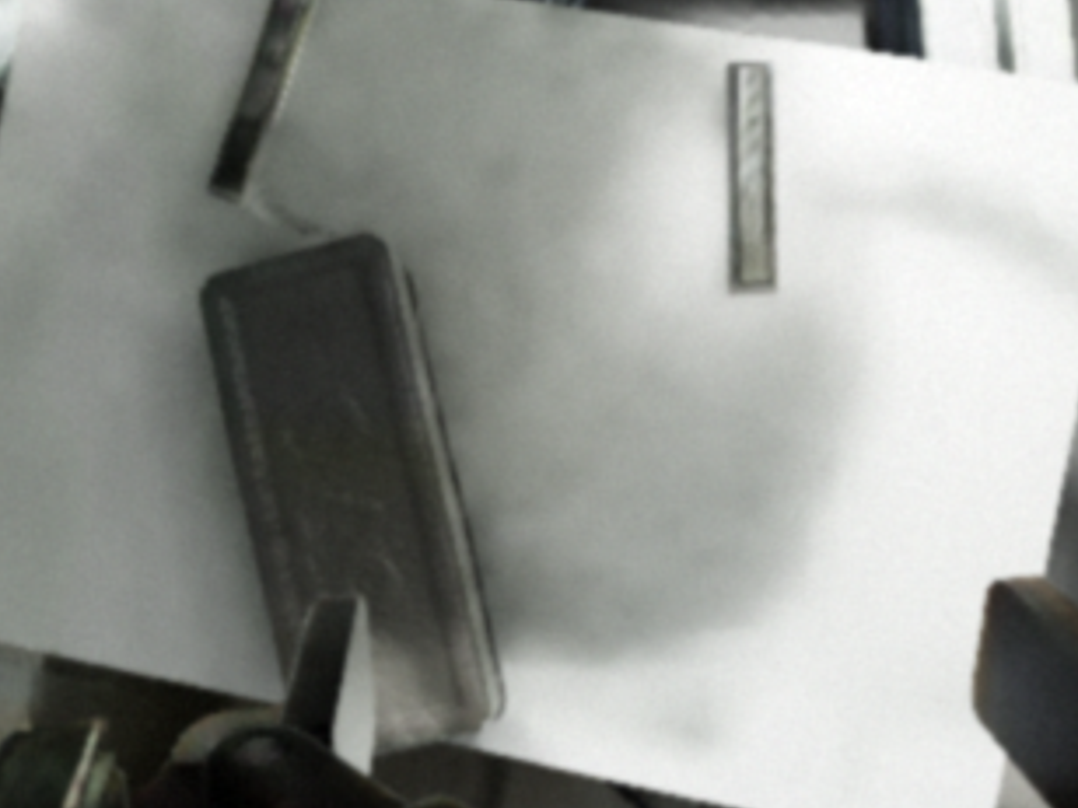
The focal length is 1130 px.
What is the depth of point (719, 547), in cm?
29.6
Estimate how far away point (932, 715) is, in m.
0.29
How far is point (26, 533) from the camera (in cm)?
31.6
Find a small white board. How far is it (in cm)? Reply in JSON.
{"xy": [638, 274], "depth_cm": 30.0}
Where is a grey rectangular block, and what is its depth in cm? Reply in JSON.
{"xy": [337, 362], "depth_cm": 27.9}
